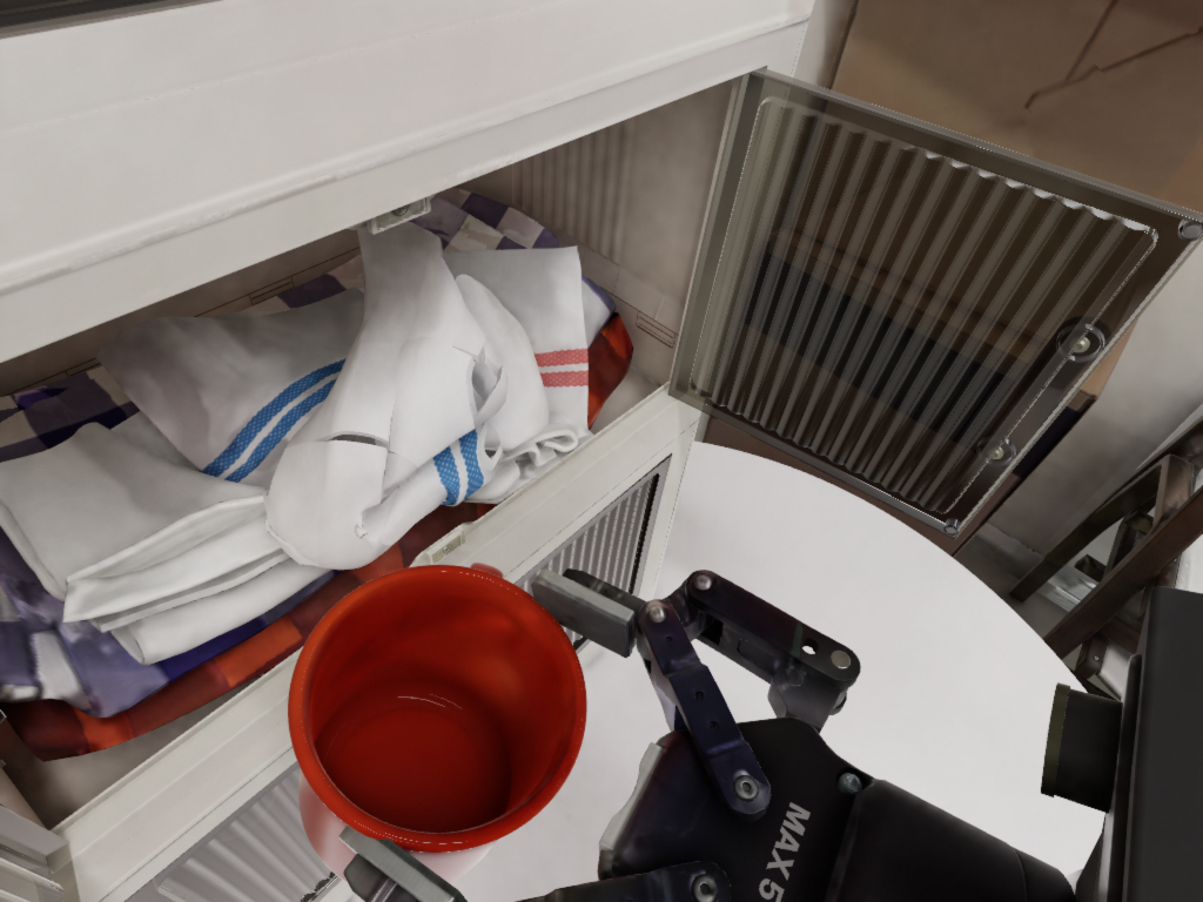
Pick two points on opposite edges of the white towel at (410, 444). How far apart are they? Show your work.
True size ≈ 16.2 cm
Edges: (368, 563), (470, 276)
Apparent size = √((470 - 368)² + (563 - 276)²) = 305 px
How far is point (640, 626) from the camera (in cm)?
22.2
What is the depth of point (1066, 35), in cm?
86.1
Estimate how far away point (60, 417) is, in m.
0.412
